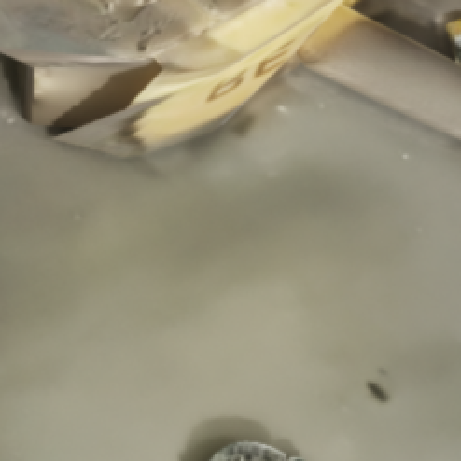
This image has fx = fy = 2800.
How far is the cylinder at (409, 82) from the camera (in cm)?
190.7
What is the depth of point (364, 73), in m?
1.910
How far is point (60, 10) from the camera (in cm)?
181.0
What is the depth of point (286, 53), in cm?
186.4
